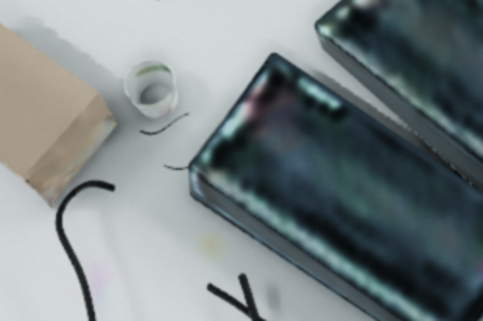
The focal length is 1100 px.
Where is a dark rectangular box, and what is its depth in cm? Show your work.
Location: (438, 237)
Edges: (313, 278), (406, 141)
Apparent span = sqrt((406 - 313)**2 + (278 - 141)**2) = 166 px
Actual span ~ 13.4 cm
Distance from the camera = focal length * actual span / apparent span = 1100 * 13.4 / 166 = 88.8 cm
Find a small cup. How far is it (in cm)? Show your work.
Location: (155, 89)
Edges: (151, 59), (151, 118)
Apparent span = 118 - 59 = 59 px
Actual span ~ 5.2 cm
Distance from the camera = focal length * actual span / apparent span = 1100 * 5.2 / 59 = 96.9 cm
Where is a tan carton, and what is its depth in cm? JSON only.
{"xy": [11, 84], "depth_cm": 91.9}
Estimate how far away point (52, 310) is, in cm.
92.5
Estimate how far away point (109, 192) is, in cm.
96.5
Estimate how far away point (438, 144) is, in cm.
91.8
